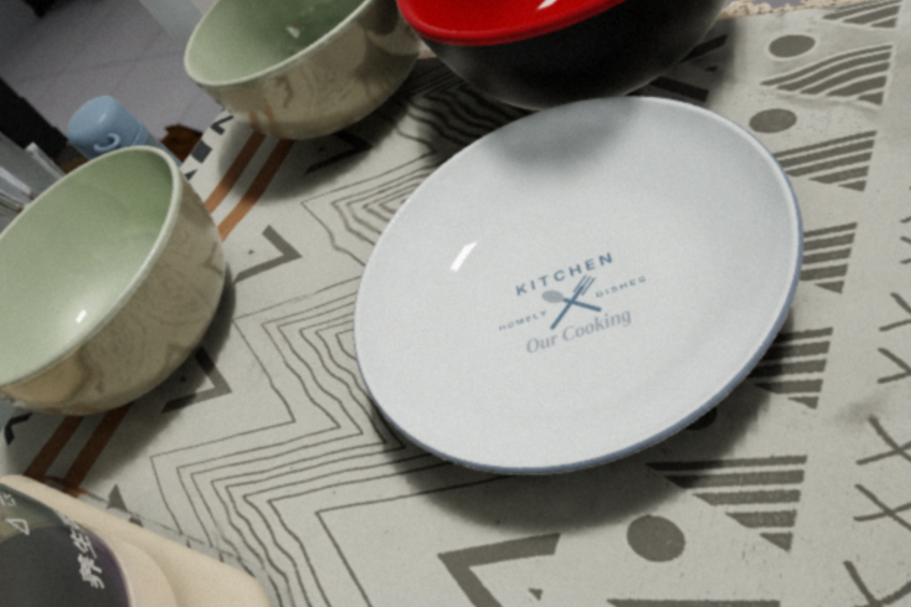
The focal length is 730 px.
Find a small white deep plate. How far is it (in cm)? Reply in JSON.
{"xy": [513, 278], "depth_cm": 30.7}
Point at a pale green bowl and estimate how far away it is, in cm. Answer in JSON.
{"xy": [130, 307], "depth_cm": 31.9}
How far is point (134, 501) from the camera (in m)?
0.344
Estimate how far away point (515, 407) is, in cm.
27.0
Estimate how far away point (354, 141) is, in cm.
43.2
